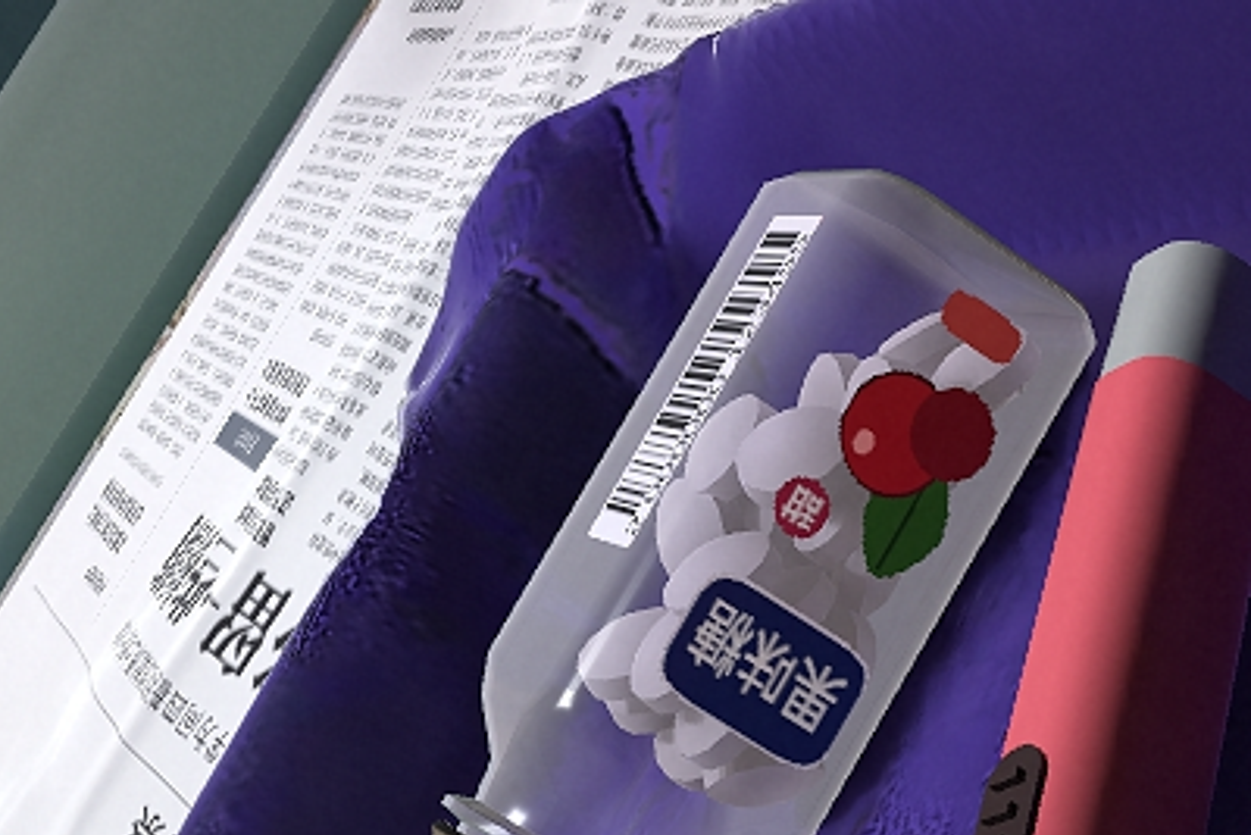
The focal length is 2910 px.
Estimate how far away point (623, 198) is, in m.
0.339
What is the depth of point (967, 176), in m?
0.302
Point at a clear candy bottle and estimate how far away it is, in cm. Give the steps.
Location: (845, 539)
Edges: (602, 459), (922, 646)
Size in pixels = √((922 - 602)² + (646 - 459)²) = 371 px
Real size ≈ 3.6 cm
Distance from the camera = focal length × real size / size in pixels = 2910 × 3.6 / 371 = 28.2 cm
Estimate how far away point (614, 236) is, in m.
0.338
